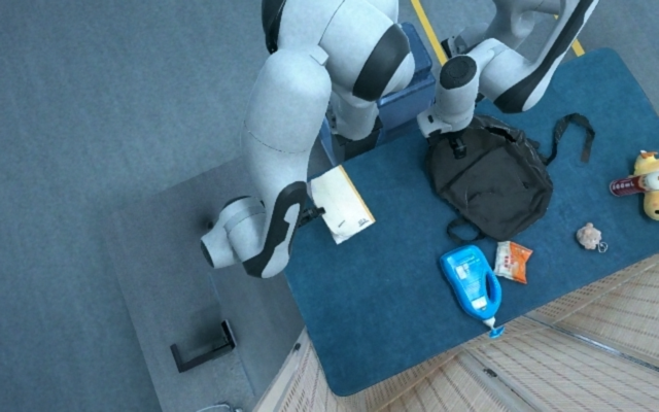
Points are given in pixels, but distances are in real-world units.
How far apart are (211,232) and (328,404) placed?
2.114 ft

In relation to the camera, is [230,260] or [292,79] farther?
[230,260]

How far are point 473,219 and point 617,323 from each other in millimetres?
591

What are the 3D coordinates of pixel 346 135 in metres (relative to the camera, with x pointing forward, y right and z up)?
(1.020, 0.059, 0.247)

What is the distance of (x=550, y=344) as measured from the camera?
39.25 inches

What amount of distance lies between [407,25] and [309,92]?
3.029ft

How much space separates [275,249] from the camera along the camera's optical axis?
1.740ft

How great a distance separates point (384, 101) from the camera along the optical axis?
1103mm

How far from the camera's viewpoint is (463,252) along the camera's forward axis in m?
0.92

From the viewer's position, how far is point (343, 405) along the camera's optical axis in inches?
39.73

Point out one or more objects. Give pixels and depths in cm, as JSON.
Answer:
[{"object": "beige plush keychain", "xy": [583, 236], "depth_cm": 93.6}, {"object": "blue detergent pump bottle", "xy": [470, 273], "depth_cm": 91.4}, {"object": "dark backpack", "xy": [515, 178], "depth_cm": 97.6}]

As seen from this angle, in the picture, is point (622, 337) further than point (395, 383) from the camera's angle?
No

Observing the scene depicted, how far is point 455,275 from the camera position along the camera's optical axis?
0.92 m

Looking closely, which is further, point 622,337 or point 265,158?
point 622,337

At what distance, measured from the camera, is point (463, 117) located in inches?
26.87

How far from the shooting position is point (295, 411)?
0.65 metres

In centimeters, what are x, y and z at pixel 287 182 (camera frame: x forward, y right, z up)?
(44.5, -6.4, 3.5)

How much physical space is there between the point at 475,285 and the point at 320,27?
33.74 inches
